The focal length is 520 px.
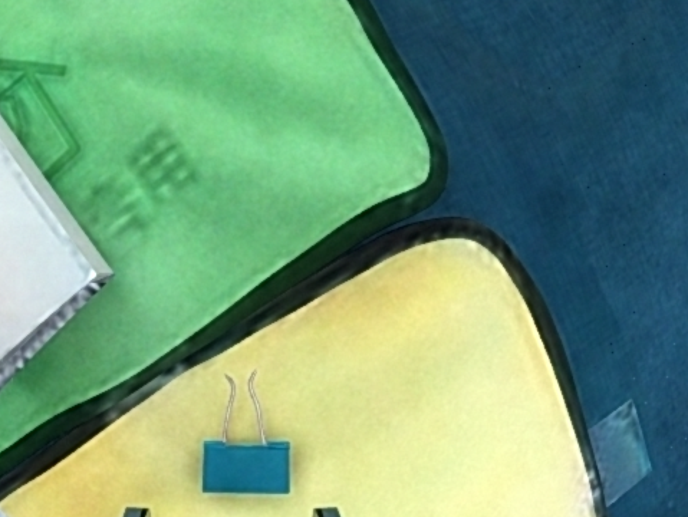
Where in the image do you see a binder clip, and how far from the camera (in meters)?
[240,466], 0.176 meters

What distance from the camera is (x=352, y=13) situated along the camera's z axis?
0.588 ft

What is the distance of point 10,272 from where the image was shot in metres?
0.14

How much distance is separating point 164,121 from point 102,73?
0.03 m

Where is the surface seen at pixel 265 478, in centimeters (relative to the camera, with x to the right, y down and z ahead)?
(-2.7, 7.9, 17.5)

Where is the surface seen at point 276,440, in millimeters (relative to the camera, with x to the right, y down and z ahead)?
(-24, 68, 186)

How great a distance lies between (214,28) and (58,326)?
4.52 inches

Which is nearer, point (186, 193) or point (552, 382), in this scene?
point (186, 193)

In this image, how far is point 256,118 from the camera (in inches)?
6.90

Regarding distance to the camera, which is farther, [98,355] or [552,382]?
[552,382]

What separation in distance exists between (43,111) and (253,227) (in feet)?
0.28

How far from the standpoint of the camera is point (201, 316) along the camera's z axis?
17.7cm

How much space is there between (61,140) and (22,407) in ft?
0.33

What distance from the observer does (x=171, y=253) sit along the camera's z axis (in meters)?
0.17

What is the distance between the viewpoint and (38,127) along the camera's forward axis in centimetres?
15.9

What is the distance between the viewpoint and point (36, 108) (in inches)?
6.24

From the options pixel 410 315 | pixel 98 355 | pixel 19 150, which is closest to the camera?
pixel 19 150

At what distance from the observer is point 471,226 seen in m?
0.19
